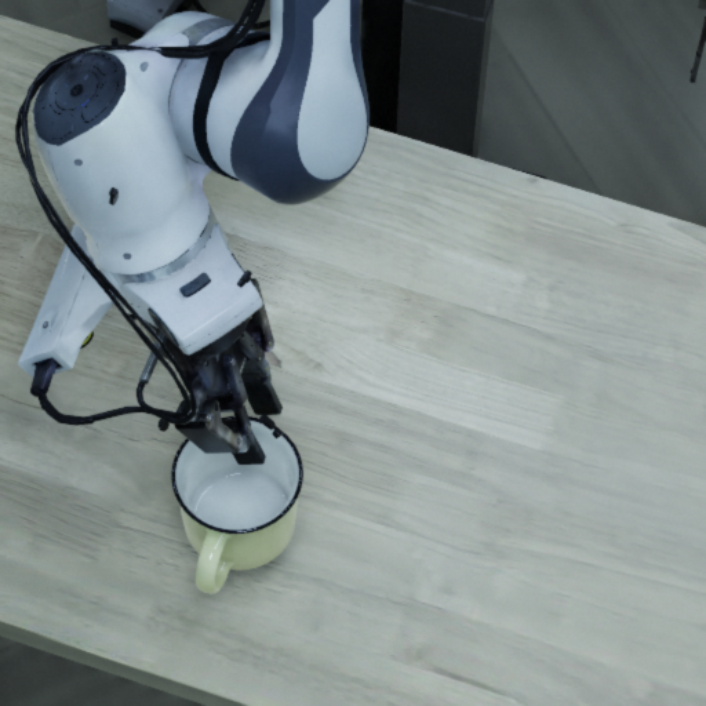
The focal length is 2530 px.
camera to pixel (506,262) distance pls
(A) 2.93 m
(B) 2.04 m
B
Tell me the distance from the viewpoint to pixel (330,659).
(A) 1.18 m
(B) 0.74 m
(C) 1.88 m
C
From this vantage point, how far off is pixel (690,466)?
(A) 4.18 m
(B) 1.96 m
B
Note to self: check how much farther pixel (640,32) is from the camera than pixel (42,640).
(A) 2.25 m
(B) 4.53 m
(C) 1.12 m
(D) 9.10 m
C
What distance is pixel (483,681) from the camera at?
(A) 1.14 m
(B) 1.87 m
B
